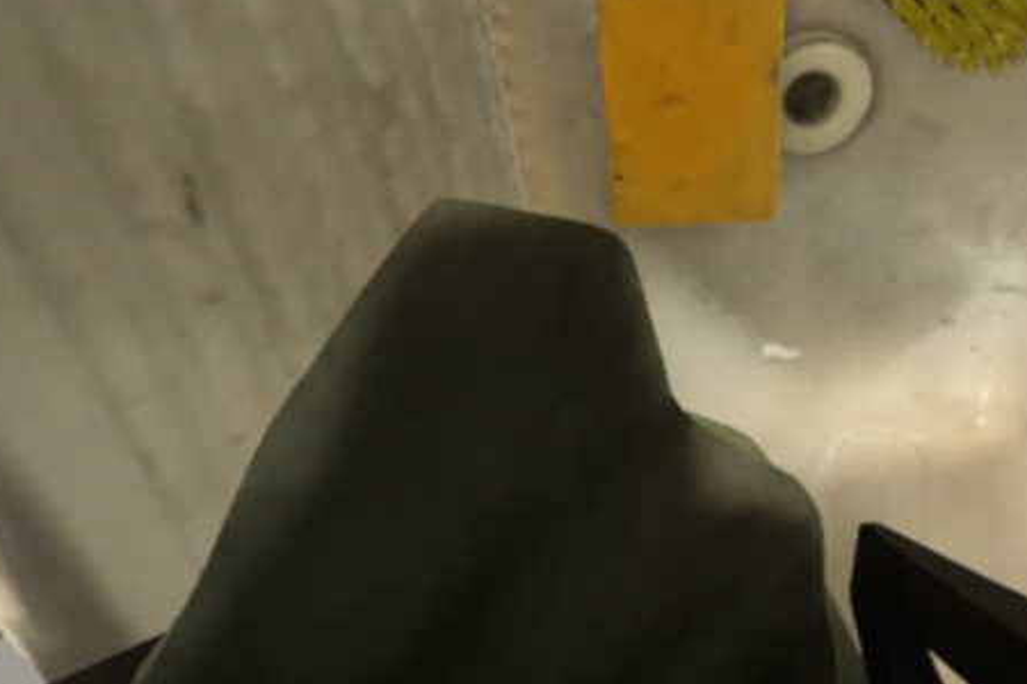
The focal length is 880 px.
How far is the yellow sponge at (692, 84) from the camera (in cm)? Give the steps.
True span ≈ 7.0 cm
Opposite edges: (602, 88), (780, 81)
Apparent span = √((780 − 602)² + (88 − 81)²) = 178 px
Depth = focal length × true span ÷ apparent span = 880 × 7.0 ÷ 178 = 34.6 cm
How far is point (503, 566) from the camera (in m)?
0.092
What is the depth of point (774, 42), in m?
0.338
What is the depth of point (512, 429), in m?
0.091
